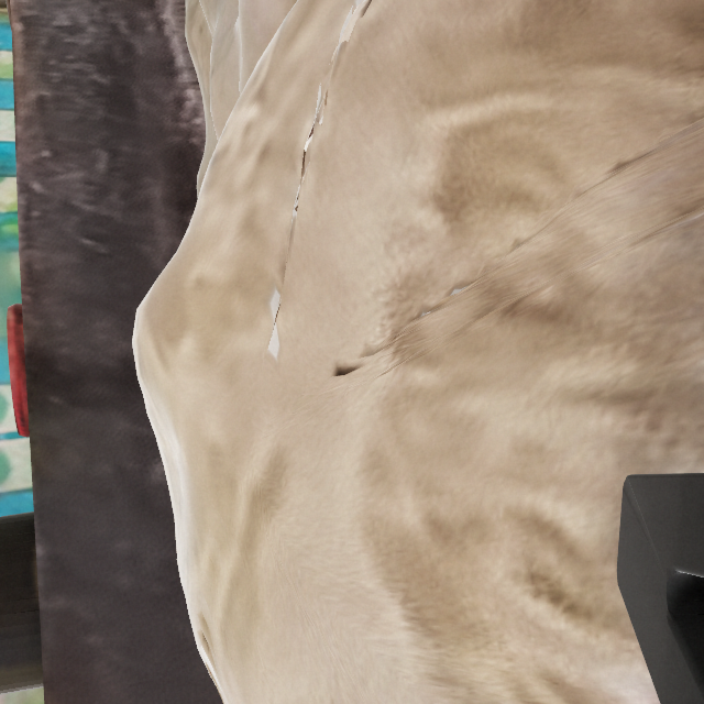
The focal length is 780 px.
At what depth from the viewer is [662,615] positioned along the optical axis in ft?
0.273

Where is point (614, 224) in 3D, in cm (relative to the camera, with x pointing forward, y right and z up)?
(10.8, 3.6, 1.8)

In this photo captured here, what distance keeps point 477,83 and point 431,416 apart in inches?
2.04

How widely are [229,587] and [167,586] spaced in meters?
0.219

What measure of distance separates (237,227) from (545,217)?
60mm

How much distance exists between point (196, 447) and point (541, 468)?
72mm

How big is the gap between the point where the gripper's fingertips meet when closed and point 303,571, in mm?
41

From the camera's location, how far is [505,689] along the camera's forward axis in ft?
0.411

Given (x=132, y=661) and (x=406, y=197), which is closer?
(x=406, y=197)

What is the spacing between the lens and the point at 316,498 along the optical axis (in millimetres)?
134

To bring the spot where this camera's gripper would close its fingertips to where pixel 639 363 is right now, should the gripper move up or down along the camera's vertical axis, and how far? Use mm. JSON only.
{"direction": "up", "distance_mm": 22}

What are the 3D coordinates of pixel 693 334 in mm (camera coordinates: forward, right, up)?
(105, 46, 2)

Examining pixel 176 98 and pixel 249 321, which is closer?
pixel 249 321

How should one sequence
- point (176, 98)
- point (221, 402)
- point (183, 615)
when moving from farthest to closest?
point (176, 98)
point (183, 615)
point (221, 402)

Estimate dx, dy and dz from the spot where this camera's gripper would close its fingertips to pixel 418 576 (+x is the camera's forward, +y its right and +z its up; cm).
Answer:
(2.9, 2.2, -1.3)

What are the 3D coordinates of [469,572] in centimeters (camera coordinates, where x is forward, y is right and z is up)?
(12.1, 1.8, -3.4)

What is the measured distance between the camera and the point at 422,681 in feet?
0.429

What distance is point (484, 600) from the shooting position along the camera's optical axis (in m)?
0.120

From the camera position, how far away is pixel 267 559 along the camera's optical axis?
139 mm

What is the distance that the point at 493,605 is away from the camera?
0.120 meters

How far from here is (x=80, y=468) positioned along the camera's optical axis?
0.371 metres

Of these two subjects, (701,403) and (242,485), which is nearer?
(701,403)

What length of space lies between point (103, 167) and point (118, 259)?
0.229 ft

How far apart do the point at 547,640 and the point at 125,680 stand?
10.35 inches

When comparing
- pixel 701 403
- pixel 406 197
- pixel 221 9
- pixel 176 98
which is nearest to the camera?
pixel 701 403

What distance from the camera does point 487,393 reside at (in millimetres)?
115

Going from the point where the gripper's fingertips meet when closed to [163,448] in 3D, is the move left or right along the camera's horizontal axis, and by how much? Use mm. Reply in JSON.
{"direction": "left", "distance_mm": 35}
